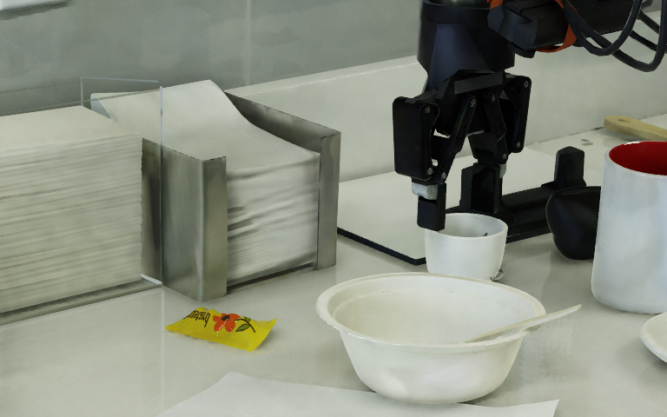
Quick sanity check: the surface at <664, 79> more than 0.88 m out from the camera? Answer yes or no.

Yes

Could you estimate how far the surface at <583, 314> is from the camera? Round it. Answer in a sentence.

The camera is 1.6 m from the surface at <583, 314>.

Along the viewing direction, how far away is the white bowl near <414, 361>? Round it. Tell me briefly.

Looks like 1.4 m.

